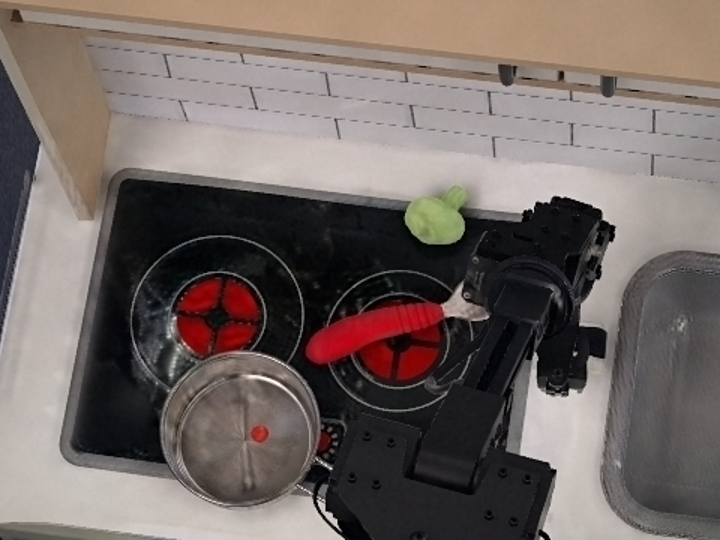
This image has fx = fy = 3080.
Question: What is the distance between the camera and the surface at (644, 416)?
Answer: Around 1.94 m.

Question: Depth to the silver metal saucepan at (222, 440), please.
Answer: Around 1.89 m.

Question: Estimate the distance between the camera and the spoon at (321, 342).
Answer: Around 1.89 m.

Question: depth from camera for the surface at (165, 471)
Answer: Around 1.88 m.

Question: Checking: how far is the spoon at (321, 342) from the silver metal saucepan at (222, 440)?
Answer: Around 0.09 m.

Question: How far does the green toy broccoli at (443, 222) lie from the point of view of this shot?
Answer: Around 1.89 m.

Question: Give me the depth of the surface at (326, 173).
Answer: Around 1.94 m.

